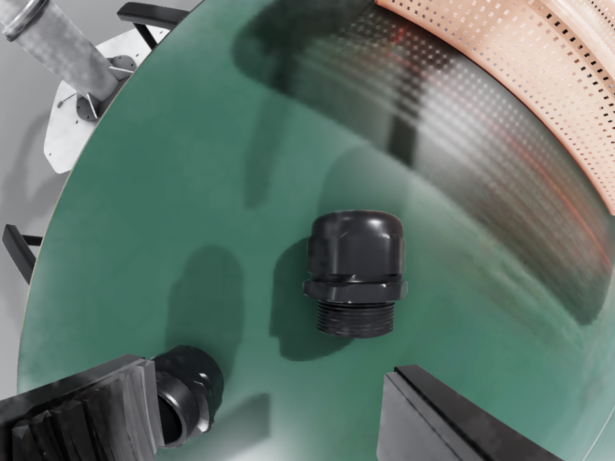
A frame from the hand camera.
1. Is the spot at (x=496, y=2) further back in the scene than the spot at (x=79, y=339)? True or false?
False
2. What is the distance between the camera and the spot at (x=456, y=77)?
143 mm
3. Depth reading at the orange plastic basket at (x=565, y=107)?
108 mm
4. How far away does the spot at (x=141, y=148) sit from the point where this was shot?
134 mm
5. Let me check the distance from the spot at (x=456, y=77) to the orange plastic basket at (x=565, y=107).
83 mm
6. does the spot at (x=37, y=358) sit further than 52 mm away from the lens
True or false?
True
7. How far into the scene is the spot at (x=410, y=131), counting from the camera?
138 mm
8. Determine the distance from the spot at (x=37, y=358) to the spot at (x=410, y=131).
311 mm
